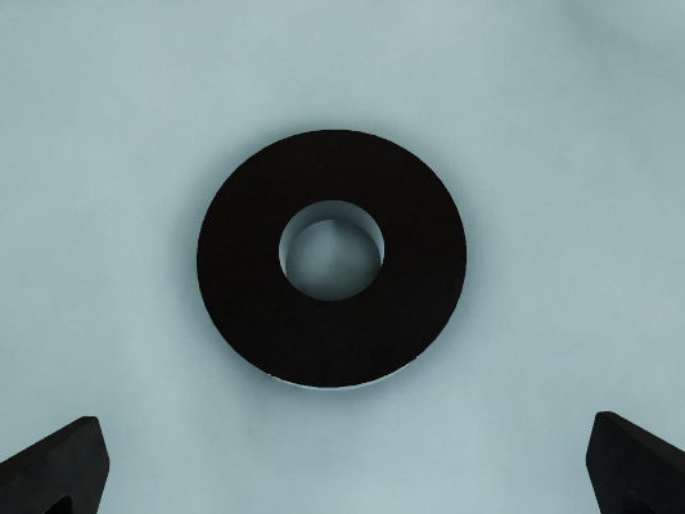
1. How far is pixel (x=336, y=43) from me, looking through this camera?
20.2 cm
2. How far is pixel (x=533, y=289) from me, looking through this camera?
17.4 cm
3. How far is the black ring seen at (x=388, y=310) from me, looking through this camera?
15.5 cm
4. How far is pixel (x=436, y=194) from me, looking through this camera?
16.5 cm
